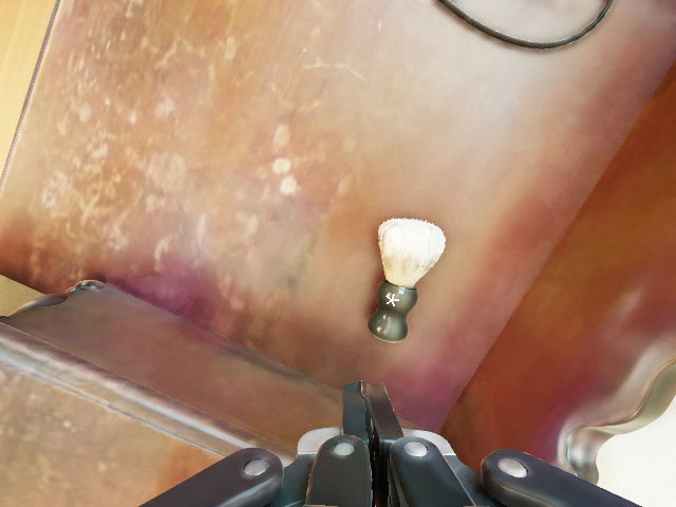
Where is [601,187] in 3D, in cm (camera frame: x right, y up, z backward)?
(22.0, 5.5, -27.5)

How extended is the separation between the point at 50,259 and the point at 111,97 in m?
0.151

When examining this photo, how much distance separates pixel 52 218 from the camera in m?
0.285

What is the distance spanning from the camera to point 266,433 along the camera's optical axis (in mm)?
225

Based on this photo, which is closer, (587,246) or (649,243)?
(649,243)

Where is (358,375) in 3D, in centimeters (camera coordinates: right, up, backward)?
(2.0, -11.7, -31.7)

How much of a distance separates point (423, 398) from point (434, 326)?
0.247 feet

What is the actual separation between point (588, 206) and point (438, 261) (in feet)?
0.431

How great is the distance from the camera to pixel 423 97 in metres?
0.269

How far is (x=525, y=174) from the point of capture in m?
0.282

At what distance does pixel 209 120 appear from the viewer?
27.1 cm

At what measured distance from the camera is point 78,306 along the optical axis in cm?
25.1

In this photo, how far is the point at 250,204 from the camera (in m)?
0.284

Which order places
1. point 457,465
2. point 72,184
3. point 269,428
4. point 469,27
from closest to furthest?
point 457,465 < point 269,428 < point 469,27 < point 72,184

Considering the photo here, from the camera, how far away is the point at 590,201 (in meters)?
0.279

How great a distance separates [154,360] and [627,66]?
432 millimetres

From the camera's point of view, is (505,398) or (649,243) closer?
(649,243)
